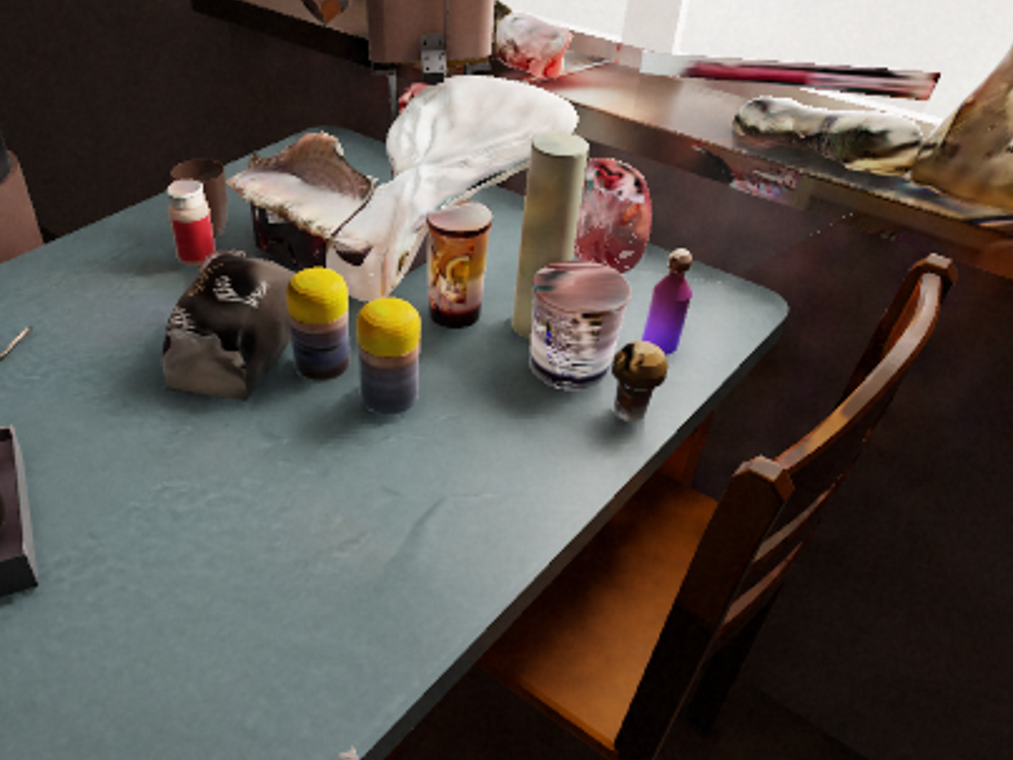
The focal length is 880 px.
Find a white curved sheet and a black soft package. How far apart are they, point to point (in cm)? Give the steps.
White curved sheet: at (460, 136), depth ≈ 98.8 cm
Black soft package: at (224, 354), depth ≈ 87.4 cm
Gap across the image ≈ 35.1 cm
Depth gap = 98.8 − 87.4 = 11.4 cm
Straight-line distance = √(gap across the image² + depth gap²) = √(35.1² + 11.4²) = 36.9 cm
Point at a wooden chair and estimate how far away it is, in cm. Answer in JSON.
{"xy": [640, 598], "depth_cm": 107.9}
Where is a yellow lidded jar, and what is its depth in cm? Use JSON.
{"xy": [324, 362], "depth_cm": 91.0}
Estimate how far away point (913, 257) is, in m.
0.965
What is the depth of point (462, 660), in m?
0.691
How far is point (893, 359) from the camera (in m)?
0.705
